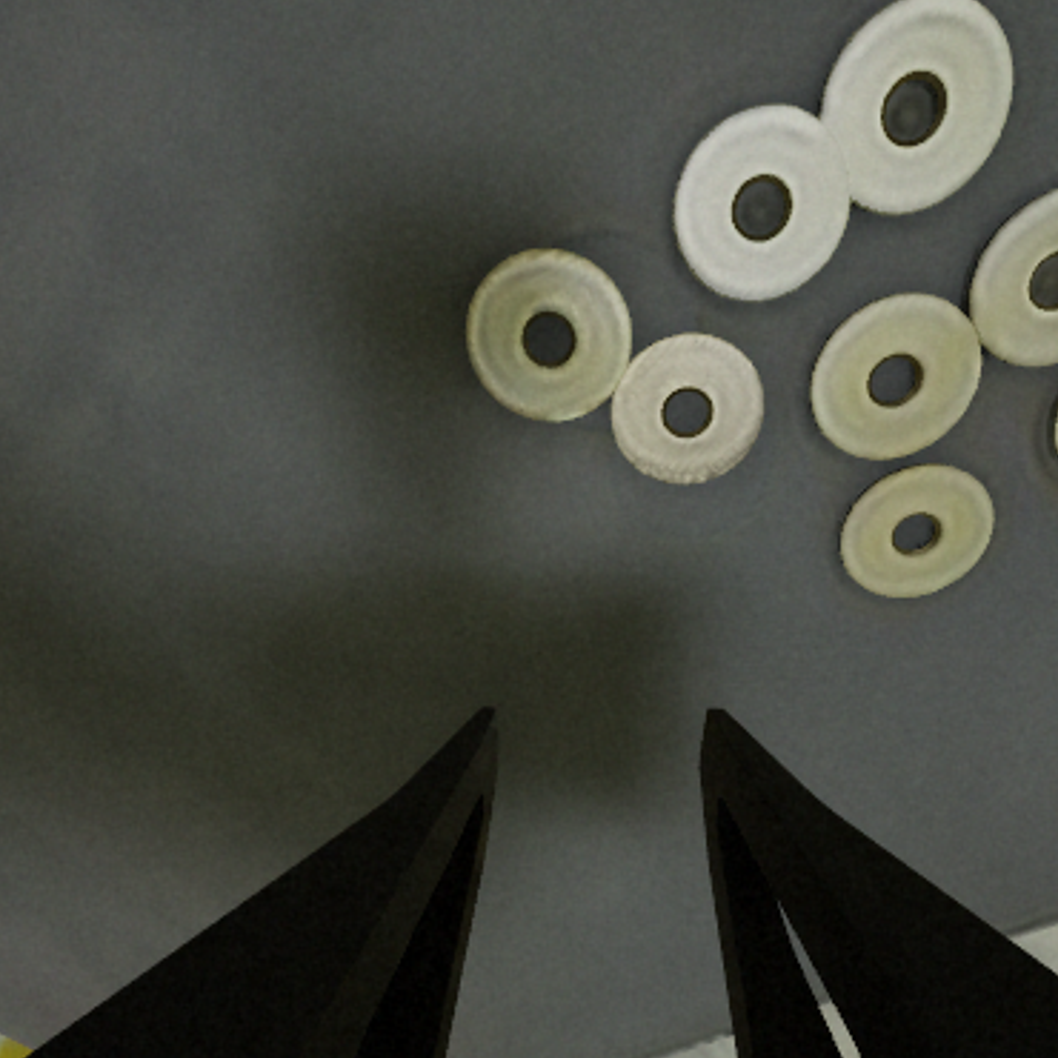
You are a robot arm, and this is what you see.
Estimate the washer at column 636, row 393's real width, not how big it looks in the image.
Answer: 0.030 m
